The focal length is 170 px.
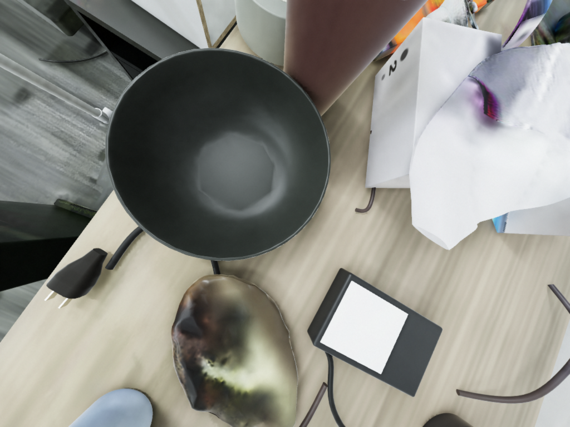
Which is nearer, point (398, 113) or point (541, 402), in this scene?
point (398, 113)

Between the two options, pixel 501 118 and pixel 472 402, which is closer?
pixel 501 118

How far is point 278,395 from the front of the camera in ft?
0.57

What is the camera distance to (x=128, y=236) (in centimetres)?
17.0

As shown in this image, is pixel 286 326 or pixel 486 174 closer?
pixel 486 174

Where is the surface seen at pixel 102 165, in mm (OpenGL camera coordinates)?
(-843, 220, -800)

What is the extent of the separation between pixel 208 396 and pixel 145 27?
2.273 ft

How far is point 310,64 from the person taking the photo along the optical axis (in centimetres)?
13.0

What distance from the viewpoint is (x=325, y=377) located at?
0.663 ft

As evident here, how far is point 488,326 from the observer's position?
0.804ft

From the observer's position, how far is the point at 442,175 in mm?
135

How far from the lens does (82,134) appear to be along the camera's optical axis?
79.2 cm

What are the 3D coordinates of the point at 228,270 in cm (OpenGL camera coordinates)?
(-6.2, -6.2, -18.9)

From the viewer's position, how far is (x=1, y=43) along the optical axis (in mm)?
756

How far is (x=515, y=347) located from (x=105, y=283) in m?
0.53

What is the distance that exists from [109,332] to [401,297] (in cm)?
32.6

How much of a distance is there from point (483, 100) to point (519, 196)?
9.3 centimetres
